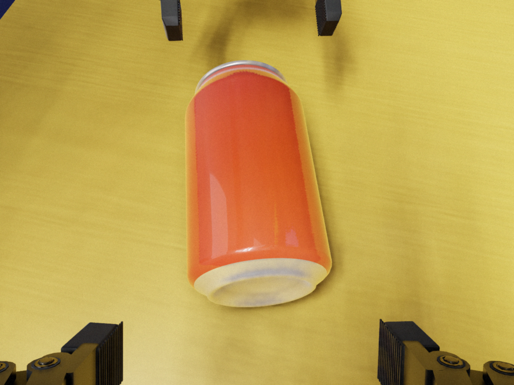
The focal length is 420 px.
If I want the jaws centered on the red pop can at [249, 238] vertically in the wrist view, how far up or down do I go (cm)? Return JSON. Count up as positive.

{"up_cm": 2.2}

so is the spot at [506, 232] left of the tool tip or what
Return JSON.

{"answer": false}

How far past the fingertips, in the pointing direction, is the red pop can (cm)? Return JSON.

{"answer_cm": 4.8}

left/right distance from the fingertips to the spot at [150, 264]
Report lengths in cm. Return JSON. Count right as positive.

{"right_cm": -5.5}

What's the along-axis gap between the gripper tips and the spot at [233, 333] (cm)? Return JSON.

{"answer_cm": 8.8}

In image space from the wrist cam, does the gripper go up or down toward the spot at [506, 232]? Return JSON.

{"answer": "up"}

